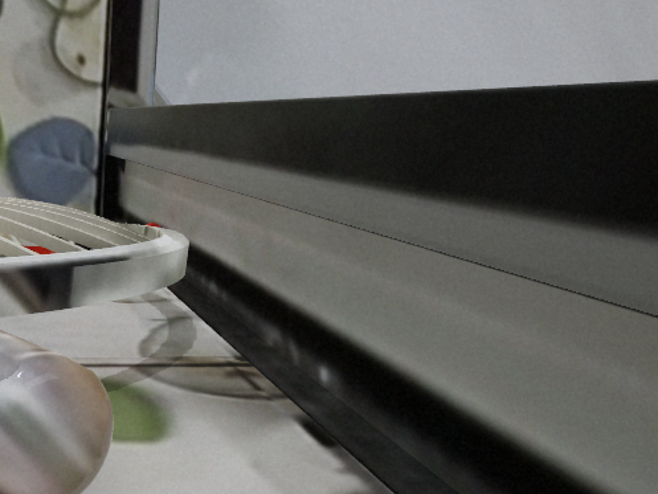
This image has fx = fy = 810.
Give me the range from the camera to pixel (69, 444).

roughly 4 inches

Please give distance of pixel (78, 265) from pixel (69, 444).

roughly 2 inches

Depth check: which is nearer the camera, pixel (105, 265) or pixel (24, 480)?

pixel (24, 480)

If I'm looking through this camera, how far away is pixel (33, 470)?

roughly 4 inches

Estimate the true distance between pixel (1, 261) and pixel (33, 470).

roughly 2 inches

Determine whether pixel (85, 399) is positioned farther from the camera than pixel (78, 265). Answer yes or no.

no

